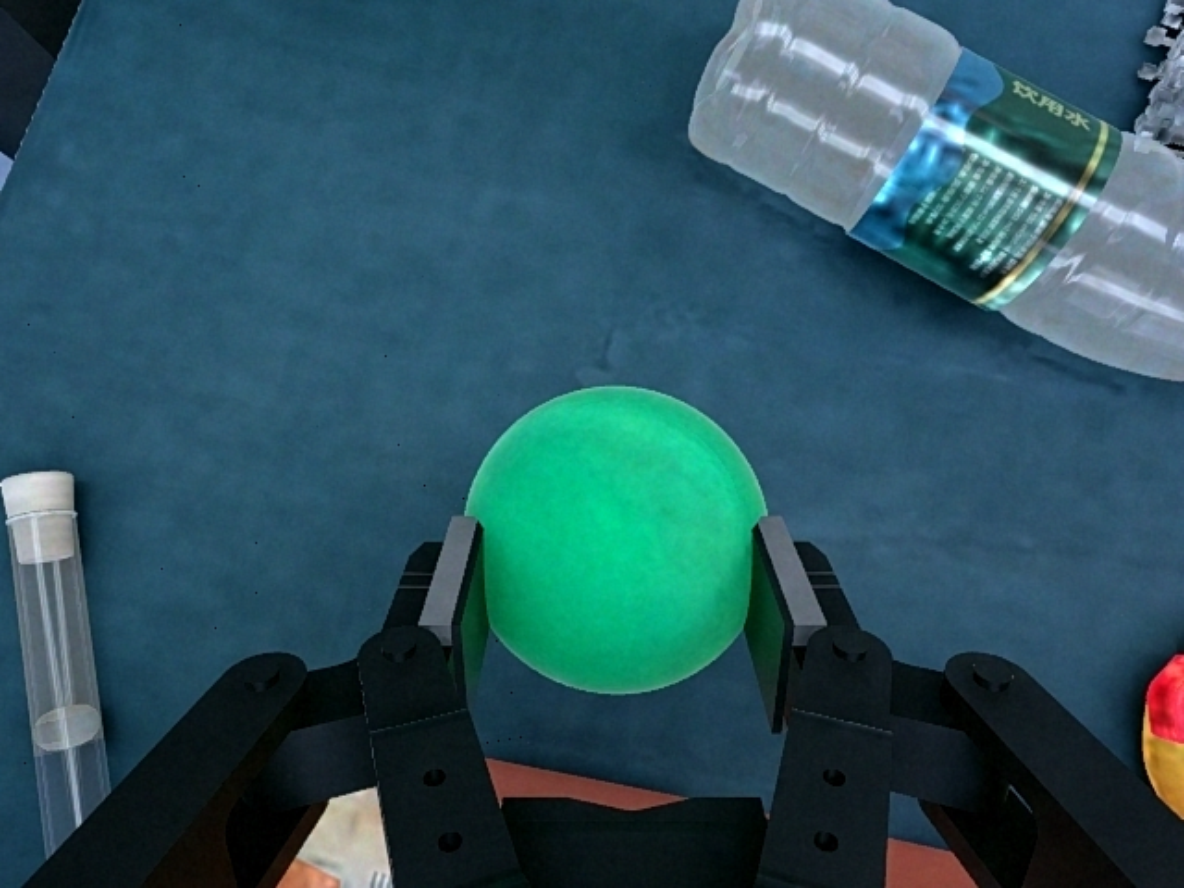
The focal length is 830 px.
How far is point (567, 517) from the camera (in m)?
0.145
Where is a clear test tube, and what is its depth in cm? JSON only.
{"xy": [65, 781], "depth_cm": 25.1}
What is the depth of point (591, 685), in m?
0.158
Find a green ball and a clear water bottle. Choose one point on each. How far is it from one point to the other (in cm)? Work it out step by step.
Green ball: at (568, 579), depth ≈ 14.4 cm
Clear water bottle: at (872, 158), depth ≈ 24.6 cm
Gap across the image ≈ 13.8 cm
Depth gap = 24.6 - 14.4 = 10.2 cm
Straight-line distance = sqrt(gap across the image^2 + depth gap^2) = sqrt(13.8^2 + 10.2^2) = 17.2 cm
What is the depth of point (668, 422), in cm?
15.5
